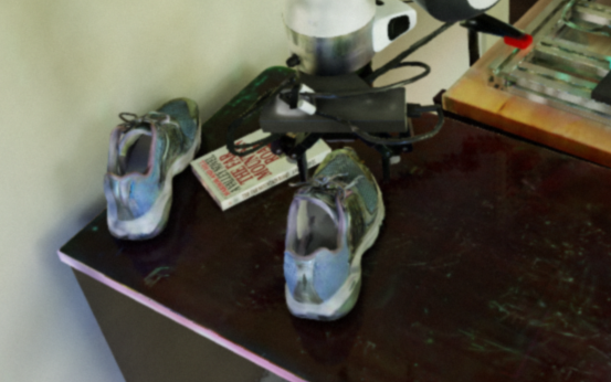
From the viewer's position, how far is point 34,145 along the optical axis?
1245 millimetres

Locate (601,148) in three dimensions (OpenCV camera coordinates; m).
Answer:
(0.416, -0.060, 1.273)

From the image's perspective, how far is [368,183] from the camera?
3.950ft

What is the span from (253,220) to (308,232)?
0.382 ft

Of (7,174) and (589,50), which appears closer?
(7,174)

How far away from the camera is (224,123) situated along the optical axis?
1.417 m

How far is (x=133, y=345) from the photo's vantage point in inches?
52.26

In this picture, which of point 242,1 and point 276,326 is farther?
point 242,1

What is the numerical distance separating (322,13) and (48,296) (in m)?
0.726

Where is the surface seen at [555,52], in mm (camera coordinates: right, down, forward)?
(382, -212, 1388)

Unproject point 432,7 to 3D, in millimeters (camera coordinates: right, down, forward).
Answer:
(111, -161, 796)

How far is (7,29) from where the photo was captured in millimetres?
1152

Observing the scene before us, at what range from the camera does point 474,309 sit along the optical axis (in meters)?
1.084

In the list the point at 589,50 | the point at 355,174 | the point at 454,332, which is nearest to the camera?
the point at 454,332

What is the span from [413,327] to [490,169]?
0.289 m

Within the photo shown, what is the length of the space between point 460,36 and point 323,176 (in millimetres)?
1207

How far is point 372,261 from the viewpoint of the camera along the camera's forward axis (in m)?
1.164

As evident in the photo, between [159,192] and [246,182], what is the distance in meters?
0.121

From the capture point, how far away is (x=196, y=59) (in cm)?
145.8

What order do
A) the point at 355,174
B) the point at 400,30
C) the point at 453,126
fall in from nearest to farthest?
the point at 400,30 → the point at 355,174 → the point at 453,126

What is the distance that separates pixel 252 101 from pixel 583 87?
1.659 ft

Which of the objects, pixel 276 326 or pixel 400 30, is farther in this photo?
pixel 276 326

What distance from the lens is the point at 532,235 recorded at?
1156 mm
